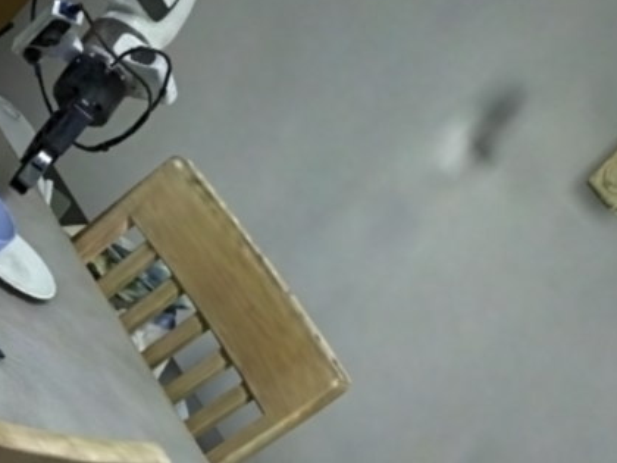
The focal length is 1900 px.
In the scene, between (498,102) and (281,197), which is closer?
(498,102)

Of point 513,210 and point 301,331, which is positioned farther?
point 513,210

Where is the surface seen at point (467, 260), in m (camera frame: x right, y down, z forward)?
(0.250, 0.046, 2.978)

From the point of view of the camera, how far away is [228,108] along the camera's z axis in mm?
3372

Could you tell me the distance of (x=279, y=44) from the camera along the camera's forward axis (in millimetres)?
3347

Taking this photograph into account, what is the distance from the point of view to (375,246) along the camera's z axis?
10.140 feet

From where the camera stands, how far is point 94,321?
7.079 feet

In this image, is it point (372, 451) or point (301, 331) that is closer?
point (301, 331)

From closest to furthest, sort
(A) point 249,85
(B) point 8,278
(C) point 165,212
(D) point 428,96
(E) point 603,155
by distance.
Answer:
(B) point 8,278, (C) point 165,212, (E) point 603,155, (D) point 428,96, (A) point 249,85

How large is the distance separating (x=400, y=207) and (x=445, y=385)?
0.323m

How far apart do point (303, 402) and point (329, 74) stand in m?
1.176

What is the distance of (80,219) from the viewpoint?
3406mm

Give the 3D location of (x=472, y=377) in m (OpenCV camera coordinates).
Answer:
(0.251, 0.223, 2.907)

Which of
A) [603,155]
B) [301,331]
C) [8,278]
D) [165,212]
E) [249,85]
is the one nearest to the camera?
[8,278]

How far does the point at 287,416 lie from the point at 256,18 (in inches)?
53.52

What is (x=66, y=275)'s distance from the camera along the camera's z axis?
2.203 metres

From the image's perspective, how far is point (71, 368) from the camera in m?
2.001

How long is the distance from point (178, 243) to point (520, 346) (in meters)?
0.723

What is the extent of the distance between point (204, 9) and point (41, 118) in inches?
16.11

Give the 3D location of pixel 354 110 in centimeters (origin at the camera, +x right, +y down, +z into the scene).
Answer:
(7.8, -20.3, 320.3)

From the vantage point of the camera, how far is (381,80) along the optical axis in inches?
125.62

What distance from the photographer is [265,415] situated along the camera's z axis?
7.199 feet

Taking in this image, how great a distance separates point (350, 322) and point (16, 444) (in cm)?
164.0
